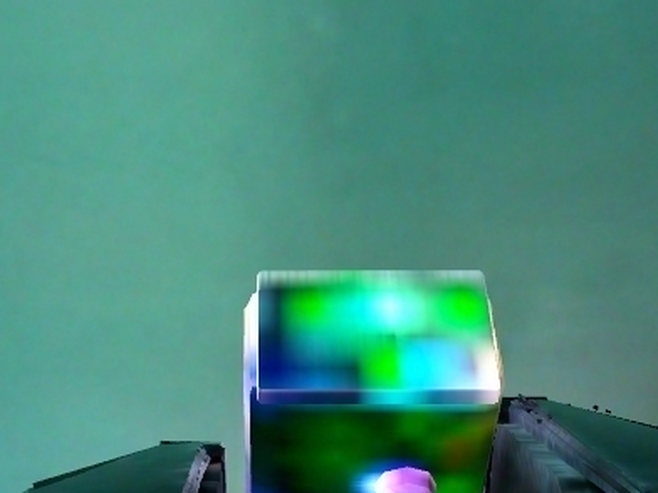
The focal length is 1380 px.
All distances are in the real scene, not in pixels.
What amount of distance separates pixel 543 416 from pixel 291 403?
13 mm

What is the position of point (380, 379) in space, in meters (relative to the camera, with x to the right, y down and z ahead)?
(0.002, 0.006, 0.066)

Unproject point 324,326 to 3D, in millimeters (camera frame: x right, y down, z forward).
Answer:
(0, 4, 68)

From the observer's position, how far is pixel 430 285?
0.070 m

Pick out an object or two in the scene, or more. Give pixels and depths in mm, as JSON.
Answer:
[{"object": "optical module", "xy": [368, 420], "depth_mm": 69}]

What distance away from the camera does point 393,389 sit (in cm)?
6.6

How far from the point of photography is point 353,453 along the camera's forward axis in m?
0.071

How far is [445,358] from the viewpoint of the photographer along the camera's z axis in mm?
67

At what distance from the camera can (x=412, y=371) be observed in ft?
0.217

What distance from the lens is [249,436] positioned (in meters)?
0.070

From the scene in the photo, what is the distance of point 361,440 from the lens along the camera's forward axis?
7.0 centimetres

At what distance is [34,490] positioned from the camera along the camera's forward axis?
5.9cm
